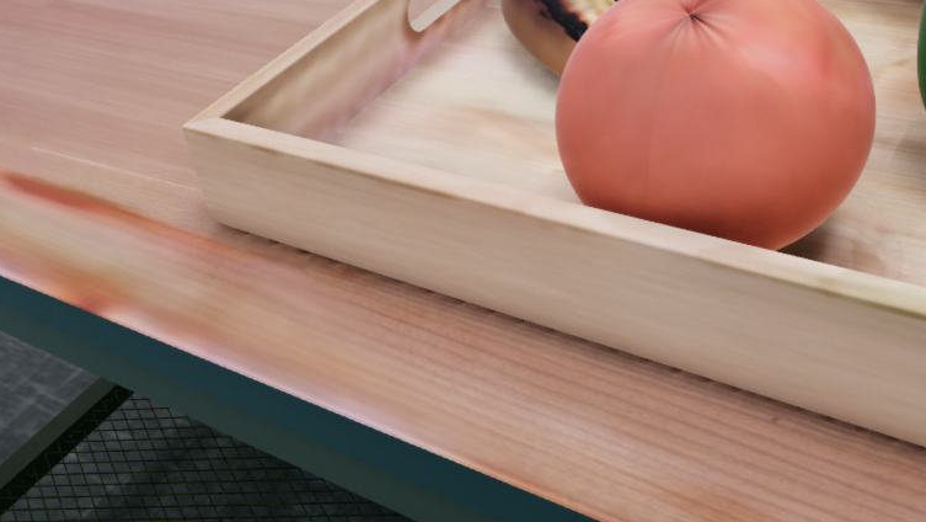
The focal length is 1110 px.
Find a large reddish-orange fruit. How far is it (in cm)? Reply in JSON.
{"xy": [660, 112], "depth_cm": 24.6}
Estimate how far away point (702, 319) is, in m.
0.246
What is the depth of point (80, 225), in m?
0.360
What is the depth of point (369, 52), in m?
0.384
